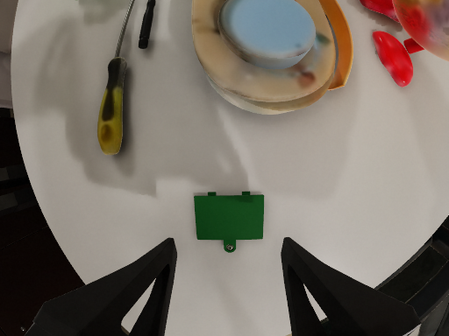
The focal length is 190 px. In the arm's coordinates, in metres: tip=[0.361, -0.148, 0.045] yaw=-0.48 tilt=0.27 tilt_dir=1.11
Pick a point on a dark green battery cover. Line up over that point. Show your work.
Dark green battery cover: at (225, 227)
Spot straight below the gripper: (229, 227)
Error right in the image: about -0.004 m
Error up in the image: about 0.000 m
Image right, in the arm's axes = (cos(yaw), sin(yaw)) = (cos(-0.48), sin(-0.48)) = (0.887, -0.462)
Image up, in the arm's axes = (-sin(yaw), cos(yaw)) = (0.462, 0.887)
Move = error right * image right + error up * image up = -0.004 * (0.887, -0.462) + 0.000 * (0.462, 0.887) = (-0.004, 0.002) m
Goal = tip + move = (0.361, -0.148) + (-0.004, 0.002) = (0.357, -0.146) m
Length of the move = sqrt((-0.004)^2 + 0.002^2) = 0.004 m
Lined up to begin with (within 0.02 m)? 0.004 < 0.02, so yes
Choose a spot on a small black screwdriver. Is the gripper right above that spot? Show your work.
Small black screwdriver: at (147, 20)
Spot straight below the gripper: (229, 227)
Error right in the image: about -0.058 m
Error up in the image: about 0.153 m
Image right, in the arm's axes = (cos(yaw), sin(yaw)) = (cos(-0.48), sin(-0.48)) = (0.887, -0.462)
Image up, in the arm's axes = (-sin(yaw), cos(yaw)) = (0.462, 0.887)
Move = error right * image right + error up * image up = -0.058 * (0.887, -0.462) + 0.153 * (0.462, 0.887) = (0.019, 0.163) m
Goal = tip + move = (0.361, -0.148) + (0.019, 0.163) = (0.380, 0.015) m
Length of the move = sqrt(0.019^2 + 0.163^2) = 0.164 m
Lined up (within 0.02 m)? 0.164 >= 0.02, so no
